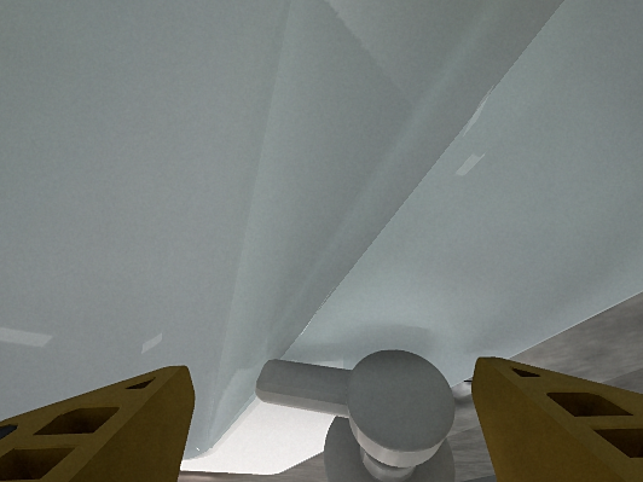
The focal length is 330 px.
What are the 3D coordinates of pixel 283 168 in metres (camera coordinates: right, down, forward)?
(-0.017, -0.032, 0.148)

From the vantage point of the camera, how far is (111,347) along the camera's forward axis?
0.723 ft

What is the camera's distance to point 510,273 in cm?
6.9

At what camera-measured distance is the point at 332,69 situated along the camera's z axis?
0.11 m

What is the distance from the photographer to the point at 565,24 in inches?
1.46

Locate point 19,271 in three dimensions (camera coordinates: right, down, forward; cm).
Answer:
(-18.9, 1.9, 21.2)

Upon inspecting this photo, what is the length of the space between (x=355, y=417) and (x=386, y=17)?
0.306ft

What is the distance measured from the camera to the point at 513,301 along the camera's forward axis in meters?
0.08

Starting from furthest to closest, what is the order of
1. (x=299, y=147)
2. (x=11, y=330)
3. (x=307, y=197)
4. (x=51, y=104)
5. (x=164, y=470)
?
(x=51, y=104) > (x=11, y=330) > (x=299, y=147) > (x=307, y=197) > (x=164, y=470)

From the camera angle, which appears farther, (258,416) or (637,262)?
(258,416)

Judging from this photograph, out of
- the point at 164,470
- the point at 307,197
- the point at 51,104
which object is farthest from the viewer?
the point at 51,104

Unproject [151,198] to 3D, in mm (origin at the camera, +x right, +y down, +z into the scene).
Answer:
(-124, -30, 246)

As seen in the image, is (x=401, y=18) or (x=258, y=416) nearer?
(x=401, y=18)

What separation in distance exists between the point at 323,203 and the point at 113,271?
0.20 m

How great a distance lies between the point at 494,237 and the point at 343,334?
46 millimetres

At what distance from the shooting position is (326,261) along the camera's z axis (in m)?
0.08

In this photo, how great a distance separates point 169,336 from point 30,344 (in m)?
0.08

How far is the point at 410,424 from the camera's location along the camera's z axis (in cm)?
7.7

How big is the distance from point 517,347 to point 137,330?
22.8 centimetres

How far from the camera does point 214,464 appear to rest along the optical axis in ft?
0.73

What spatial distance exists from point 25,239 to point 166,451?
21.3 centimetres

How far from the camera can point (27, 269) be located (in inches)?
8.40

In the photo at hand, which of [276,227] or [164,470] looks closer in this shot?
[164,470]
